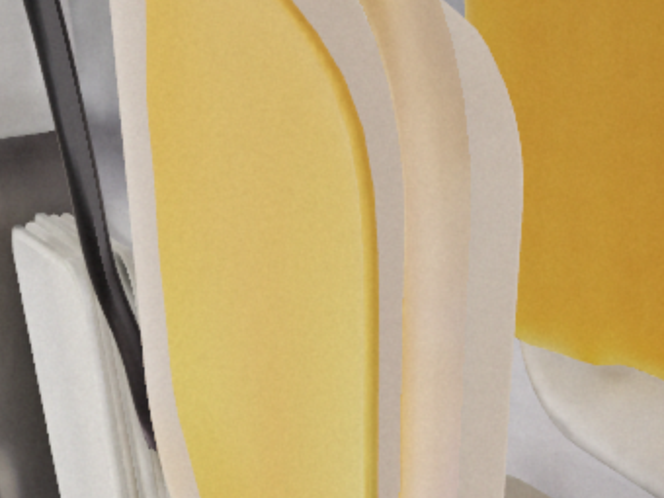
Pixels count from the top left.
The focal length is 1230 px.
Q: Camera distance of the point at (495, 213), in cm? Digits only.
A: 9.8
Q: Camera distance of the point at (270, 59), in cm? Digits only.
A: 13.6
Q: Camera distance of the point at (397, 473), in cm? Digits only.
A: 14.1
